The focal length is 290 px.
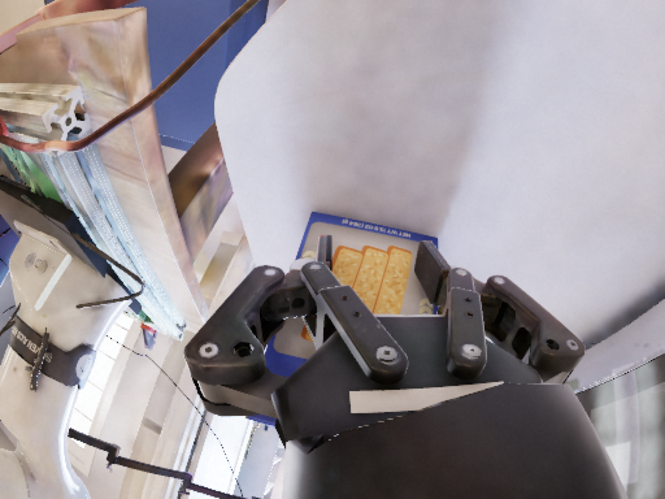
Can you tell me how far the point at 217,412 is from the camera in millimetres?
78

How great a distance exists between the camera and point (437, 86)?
0.113 metres

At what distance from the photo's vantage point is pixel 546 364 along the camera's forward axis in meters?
0.077

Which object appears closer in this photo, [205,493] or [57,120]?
[57,120]

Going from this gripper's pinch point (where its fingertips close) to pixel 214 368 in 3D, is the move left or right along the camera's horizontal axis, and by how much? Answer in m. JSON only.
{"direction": "left", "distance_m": 0.056}

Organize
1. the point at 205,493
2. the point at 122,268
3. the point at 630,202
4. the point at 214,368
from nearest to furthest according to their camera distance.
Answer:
the point at 214,368 < the point at 630,202 < the point at 122,268 < the point at 205,493

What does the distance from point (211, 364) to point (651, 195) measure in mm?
253

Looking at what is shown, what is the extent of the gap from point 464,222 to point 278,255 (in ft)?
0.508

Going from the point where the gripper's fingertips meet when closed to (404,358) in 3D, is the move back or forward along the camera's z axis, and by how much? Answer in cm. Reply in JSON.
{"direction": "back", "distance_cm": 10.1}

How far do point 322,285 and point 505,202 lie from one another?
0.407ft

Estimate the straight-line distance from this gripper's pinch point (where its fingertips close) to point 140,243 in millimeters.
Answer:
271

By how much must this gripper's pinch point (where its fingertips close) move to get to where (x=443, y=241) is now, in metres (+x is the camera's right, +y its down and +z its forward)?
(0.053, -0.007, 0.021)

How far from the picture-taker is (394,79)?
116mm

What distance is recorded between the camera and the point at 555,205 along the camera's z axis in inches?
5.65

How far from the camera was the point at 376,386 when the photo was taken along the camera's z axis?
0.069 m

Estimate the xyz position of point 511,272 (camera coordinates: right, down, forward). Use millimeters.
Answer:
(142, 18, 203)

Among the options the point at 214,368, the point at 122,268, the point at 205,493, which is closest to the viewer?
the point at 214,368

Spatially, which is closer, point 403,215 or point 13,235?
point 403,215

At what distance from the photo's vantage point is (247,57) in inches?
4.65

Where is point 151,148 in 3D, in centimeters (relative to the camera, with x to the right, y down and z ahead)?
(-13.8, -7.7, 18.5)

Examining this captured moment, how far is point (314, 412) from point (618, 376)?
1.074 feet

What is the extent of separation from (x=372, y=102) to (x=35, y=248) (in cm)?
41.0

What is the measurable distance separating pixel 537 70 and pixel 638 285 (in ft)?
0.807

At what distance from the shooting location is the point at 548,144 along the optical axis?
0.381 feet

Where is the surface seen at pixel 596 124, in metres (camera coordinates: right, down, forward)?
(0.134, -0.064, 0.096)

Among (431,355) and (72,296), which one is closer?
(431,355)

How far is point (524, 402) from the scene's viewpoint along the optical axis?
34mm
